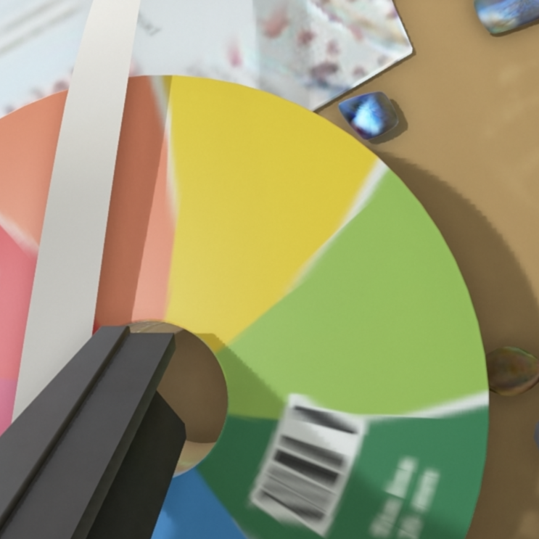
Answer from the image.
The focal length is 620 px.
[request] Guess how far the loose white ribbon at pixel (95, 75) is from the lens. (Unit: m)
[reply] 0.108 m
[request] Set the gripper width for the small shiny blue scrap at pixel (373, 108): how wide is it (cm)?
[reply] 1.1 cm
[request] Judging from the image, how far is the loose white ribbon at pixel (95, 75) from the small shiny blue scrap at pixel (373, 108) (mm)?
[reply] 64 mm
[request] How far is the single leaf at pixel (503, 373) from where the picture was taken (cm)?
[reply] 14.3 cm
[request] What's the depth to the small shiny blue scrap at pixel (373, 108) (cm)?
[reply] 14.8 cm
